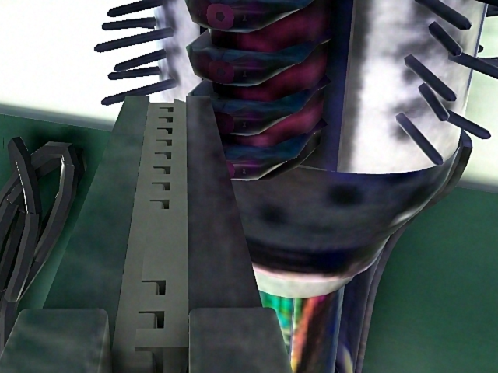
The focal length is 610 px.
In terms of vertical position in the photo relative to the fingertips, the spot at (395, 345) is further down.
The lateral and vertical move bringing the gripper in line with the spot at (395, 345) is 3 inches to the right and 4 inches down.
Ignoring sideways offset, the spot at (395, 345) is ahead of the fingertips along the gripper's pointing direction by 3 inches.
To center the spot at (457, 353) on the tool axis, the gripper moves 4 inches to the right and 4 inches down.
